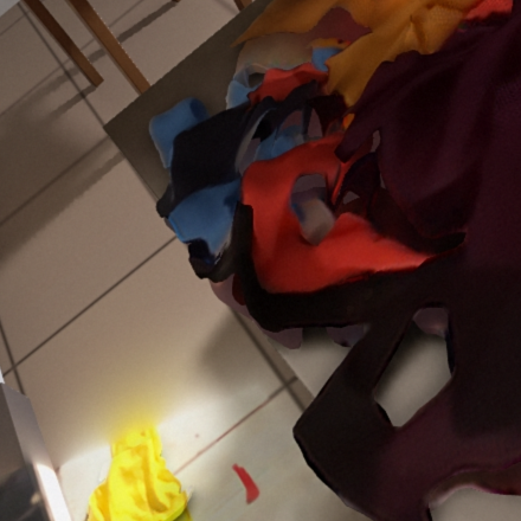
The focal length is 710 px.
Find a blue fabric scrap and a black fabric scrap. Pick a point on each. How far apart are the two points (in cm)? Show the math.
Blue fabric scrap: at (160, 134), depth ~ 40.7 cm
Black fabric scrap: at (210, 152), depth ~ 37.6 cm
Gap in the image plane ~ 3.3 cm
Depth gap = 40.7 - 37.6 = 3.1 cm
Total distance = sqrt(gap in the image plane**2 + depth gap**2) = sqrt(3.3**2 + 3.1**2) = 4.5 cm
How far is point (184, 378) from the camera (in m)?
1.358
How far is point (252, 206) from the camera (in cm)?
32.5
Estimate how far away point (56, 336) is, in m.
1.583
